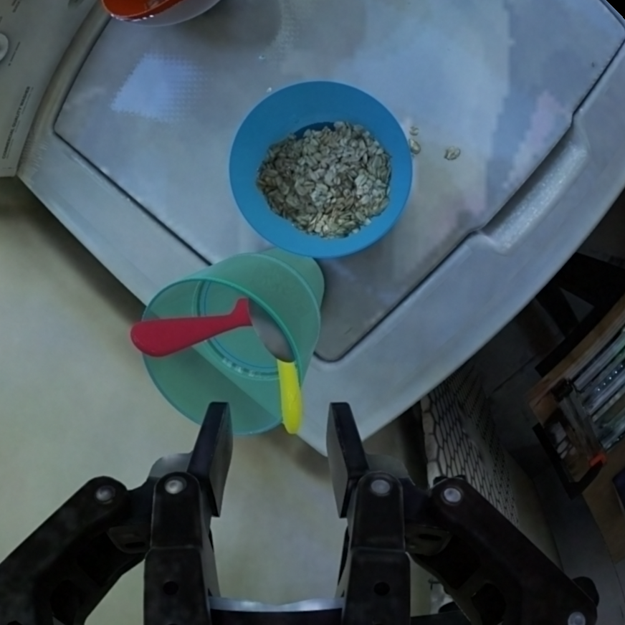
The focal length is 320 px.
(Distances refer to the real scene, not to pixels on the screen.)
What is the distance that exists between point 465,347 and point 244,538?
10.74 inches

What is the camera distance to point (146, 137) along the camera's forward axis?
243 mm

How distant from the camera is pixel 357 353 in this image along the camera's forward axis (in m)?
0.28

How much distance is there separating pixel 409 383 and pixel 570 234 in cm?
20.5

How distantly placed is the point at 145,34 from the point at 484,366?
56.25 inches

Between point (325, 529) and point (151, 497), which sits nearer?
point (151, 497)

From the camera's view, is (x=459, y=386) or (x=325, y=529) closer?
(x=325, y=529)

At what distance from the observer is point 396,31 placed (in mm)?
181

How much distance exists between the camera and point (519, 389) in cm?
121.2

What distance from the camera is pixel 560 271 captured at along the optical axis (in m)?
0.66

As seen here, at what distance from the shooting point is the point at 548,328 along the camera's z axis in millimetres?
1106

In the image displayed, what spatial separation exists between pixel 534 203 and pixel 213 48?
0.989ft

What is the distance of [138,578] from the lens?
0.16 meters

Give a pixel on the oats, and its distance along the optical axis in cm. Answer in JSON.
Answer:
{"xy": [297, 214], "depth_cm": 23.6}

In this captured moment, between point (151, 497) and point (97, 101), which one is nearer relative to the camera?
point (151, 497)

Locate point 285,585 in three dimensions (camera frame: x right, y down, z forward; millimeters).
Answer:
(-19, 265, 234)

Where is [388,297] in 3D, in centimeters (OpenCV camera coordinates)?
(6.3, -1.3, 26.3)

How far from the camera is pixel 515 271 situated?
9.29 inches
